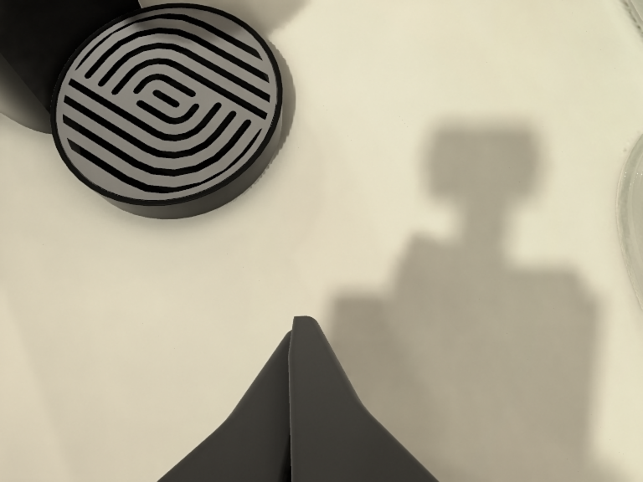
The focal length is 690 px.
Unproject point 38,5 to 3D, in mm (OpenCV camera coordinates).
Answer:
(-123, -103, 301)

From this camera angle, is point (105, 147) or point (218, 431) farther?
point (105, 147)

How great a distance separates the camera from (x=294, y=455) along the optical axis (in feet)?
0.199

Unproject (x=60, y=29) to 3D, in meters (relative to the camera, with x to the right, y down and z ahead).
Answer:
(-0.121, -0.098, 0.321)

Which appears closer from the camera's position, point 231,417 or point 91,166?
point 231,417

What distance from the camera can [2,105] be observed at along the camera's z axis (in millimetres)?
331

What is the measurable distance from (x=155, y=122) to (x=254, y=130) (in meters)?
0.046

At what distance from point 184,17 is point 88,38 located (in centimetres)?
4.8

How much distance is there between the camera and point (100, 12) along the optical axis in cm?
33.2

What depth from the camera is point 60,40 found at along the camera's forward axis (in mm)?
324

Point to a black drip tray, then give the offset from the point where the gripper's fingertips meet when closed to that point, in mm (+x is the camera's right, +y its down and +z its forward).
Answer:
[194, 150], offset (-59, -62, 227)

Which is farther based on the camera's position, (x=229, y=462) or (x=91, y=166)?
(x=91, y=166)

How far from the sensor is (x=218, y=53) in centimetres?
35.6

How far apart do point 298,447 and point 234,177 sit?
0.820 feet

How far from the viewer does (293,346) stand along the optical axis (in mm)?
89

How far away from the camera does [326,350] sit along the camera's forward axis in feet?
0.289

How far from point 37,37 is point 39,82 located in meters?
0.020

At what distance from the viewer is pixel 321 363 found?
0.272 feet
